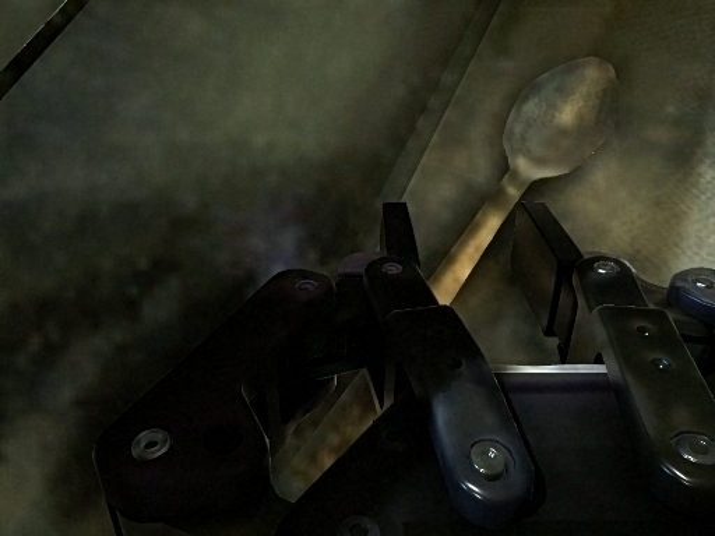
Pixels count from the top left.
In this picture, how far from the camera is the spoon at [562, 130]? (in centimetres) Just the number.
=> 19.9
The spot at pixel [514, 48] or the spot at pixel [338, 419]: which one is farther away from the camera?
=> spot at pixel [514, 48]
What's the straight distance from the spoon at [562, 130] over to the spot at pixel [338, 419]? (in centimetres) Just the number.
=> 12.1
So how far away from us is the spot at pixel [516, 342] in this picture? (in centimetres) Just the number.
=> 17.0
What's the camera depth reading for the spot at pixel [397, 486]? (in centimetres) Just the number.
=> 7.8
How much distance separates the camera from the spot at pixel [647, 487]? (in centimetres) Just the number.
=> 7.8
